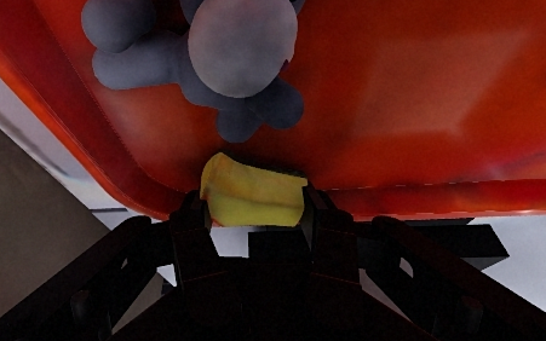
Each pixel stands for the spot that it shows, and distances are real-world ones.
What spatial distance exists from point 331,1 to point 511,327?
9.6cm

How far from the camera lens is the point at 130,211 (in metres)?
0.20

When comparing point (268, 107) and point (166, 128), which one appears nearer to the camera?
point (268, 107)

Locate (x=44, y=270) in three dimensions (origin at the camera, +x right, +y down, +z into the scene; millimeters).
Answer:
(-151, 66, 158)

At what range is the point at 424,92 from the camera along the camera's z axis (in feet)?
0.39

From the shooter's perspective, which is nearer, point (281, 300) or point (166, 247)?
point (281, 300)

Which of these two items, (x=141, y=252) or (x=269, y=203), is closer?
(x=141, y=252)

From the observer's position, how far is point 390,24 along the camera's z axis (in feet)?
0.31

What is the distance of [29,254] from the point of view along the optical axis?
0.15 meters

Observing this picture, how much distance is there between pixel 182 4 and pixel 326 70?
0.208ft

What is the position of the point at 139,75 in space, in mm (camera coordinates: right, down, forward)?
(-40, -28, 73)

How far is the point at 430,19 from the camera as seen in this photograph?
0.09m

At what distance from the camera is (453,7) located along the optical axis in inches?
3.61

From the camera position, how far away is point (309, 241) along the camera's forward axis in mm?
136

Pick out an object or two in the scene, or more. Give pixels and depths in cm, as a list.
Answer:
- yellow sponge (231,198): 12.9 cm

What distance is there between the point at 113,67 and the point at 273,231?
0.16 m

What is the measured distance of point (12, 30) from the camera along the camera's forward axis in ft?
0.22

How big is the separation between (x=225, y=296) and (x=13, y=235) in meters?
0.16
